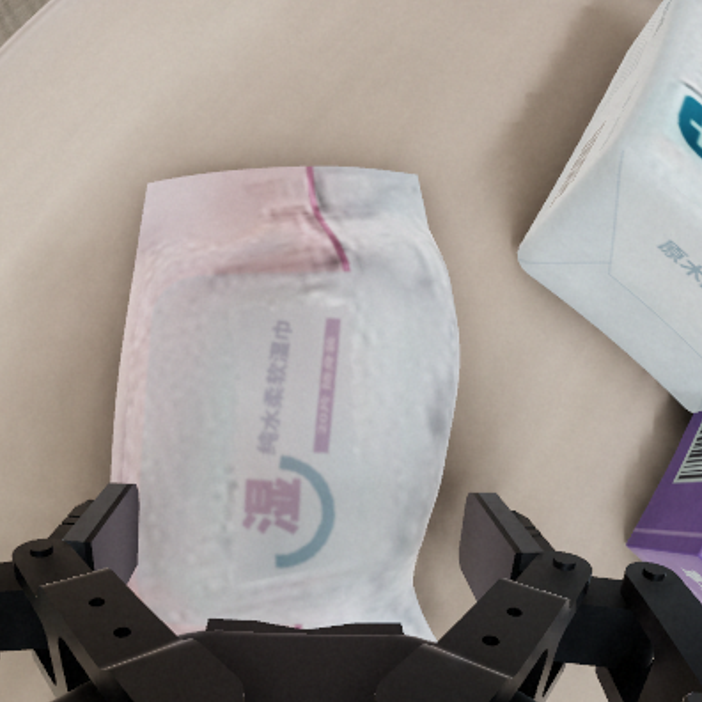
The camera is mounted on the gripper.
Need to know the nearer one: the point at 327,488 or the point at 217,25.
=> The point at 327,488.
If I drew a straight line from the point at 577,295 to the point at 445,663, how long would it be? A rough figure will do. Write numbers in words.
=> Fifteen centimetres.
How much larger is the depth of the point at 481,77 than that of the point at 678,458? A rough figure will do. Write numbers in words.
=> Three centimetres.
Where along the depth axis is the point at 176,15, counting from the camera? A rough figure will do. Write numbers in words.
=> Twenty-one centimetres.
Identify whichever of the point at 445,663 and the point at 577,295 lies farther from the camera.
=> The point at 577,295.
